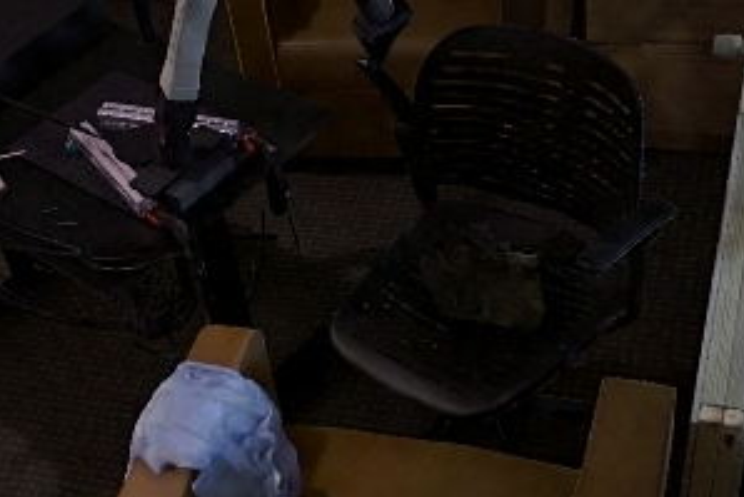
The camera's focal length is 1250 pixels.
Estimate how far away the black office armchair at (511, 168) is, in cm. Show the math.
Actual span ≈ 70.9 cm
Opposite edges: (488, 426), (525, 27)
Span in the image = √((525 - 488)² + (426 - 27)²) = 401 px
Depth = focal length · actual span / span in the image = 1250 · 70.9 / 401 = 221.0 cm
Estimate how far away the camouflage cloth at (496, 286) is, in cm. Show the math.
Actual span ≈ 24.5 cm
Opposite edges: (432, 292), (566, 280)
Span in the image = √((566 - 432)² + (292 - 280)²) = 135 px
Depth = focal length · actual span / span in the image = 1250 · 24.5 / 135 = 226.9 cm
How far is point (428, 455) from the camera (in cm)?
212.1
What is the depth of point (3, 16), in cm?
270.6
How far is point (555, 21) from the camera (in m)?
3.054
